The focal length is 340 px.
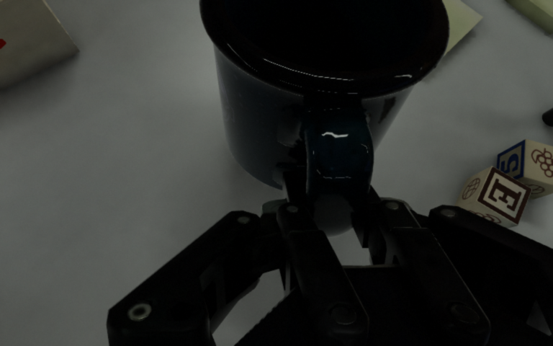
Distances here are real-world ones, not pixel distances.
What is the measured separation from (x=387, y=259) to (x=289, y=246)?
34mm

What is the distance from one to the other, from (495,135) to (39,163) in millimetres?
343

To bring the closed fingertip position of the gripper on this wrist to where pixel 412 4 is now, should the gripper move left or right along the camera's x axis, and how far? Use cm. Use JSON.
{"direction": "right", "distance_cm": 3.9}

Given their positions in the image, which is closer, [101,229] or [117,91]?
[101,229]

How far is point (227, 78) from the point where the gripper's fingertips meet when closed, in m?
0.070

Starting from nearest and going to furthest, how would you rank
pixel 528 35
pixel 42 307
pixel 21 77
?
1. pixel 42 307
2. pixel 21 77
3. pixel 528 35

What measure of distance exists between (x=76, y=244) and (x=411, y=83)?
0.222m

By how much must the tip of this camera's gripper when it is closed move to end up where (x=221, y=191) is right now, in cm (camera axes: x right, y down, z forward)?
(-6.2, 0.6, 7.0)

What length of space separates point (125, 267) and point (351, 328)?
0.194 m

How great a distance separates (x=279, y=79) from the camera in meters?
0.118

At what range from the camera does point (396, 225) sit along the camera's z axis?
0.373ft

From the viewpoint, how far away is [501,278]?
106mm

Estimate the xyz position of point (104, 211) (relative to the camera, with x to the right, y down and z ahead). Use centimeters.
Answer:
(-11.8, 2.6, 23.3)

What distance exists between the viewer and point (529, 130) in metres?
0.273

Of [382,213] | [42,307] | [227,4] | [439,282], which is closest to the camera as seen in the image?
[439,282]

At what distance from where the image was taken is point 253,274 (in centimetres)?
12.3

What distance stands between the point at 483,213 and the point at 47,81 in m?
0.331

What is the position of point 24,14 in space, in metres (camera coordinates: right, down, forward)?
(-0.166, -0.104, 0.224)

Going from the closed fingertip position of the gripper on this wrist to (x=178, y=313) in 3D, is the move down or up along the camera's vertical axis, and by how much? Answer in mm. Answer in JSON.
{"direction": "down", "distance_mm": 26}

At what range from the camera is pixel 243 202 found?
24.1cm

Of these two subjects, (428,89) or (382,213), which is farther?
(428,89)

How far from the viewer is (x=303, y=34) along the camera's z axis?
206mm

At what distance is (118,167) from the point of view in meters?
0.244

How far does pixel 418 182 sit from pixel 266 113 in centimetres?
15.9

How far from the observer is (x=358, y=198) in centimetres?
12.9

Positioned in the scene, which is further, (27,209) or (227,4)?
(27,209)

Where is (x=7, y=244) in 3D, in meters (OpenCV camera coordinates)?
(-0.176, 0.046, 0.223)
